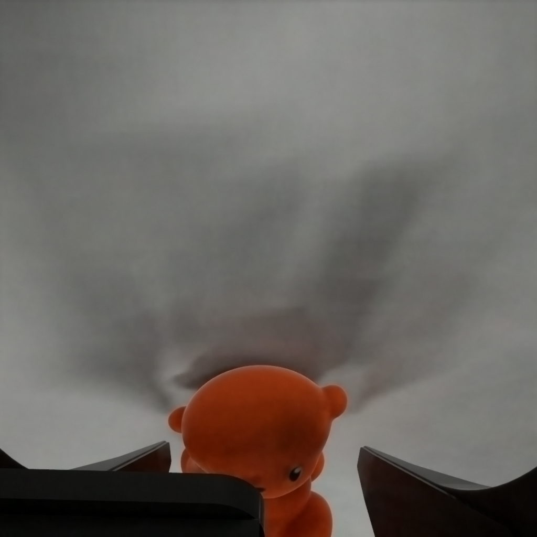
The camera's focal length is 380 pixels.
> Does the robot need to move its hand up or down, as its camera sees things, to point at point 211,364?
Up.
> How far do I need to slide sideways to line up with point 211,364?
Left: 0.019 metres.
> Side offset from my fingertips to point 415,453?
Right: 0.076 metres.
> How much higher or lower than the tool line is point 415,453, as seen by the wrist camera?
Down: 0.039 metres.
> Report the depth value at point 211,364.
Approx. 0.141 metres.
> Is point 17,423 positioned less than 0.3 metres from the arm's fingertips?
Yes.
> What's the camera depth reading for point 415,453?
Approx. 0.195 metres.
